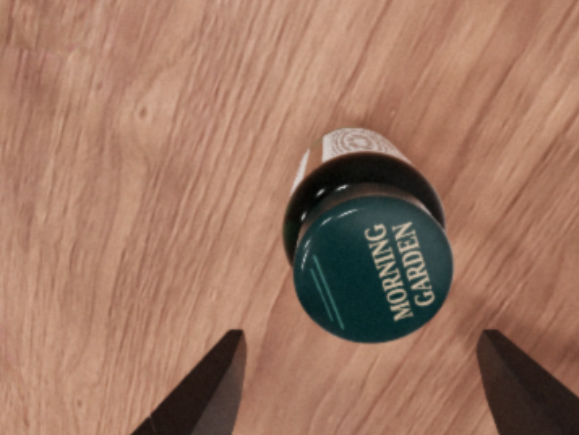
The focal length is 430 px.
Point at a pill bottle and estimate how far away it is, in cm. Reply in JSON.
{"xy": [380, 273], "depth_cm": 10.0}
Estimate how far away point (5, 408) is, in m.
0.249
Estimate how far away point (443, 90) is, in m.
0.185
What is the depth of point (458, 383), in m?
0.245
